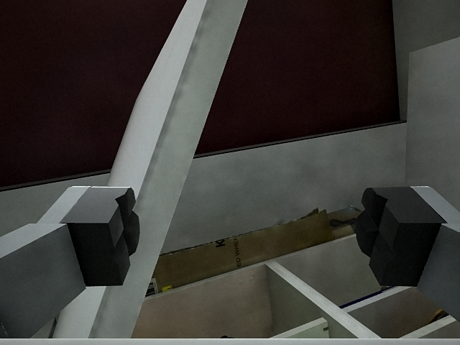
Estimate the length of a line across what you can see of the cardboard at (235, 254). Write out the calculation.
Physical span ≈ 10.6 cm
Edges: (230, 236), (240, 268)
Span in pixels = √((240 − 230)² + (268 − 236)²) = 34 px
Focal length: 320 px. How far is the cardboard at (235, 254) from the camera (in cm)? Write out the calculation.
Distance from the camera = focal length × physical span ÷ span in pixels = 320 × 10.6 ÷ 34 = 99.8 cm
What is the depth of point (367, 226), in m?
0.079
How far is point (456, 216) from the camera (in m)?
0.065
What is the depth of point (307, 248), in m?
1.044
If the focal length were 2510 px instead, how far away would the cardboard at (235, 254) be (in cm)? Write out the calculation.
Distance from the camera = focal length × physical span ÷ span in pixels = 2510 × 10.6 ÷ 34 = 782.5 cm
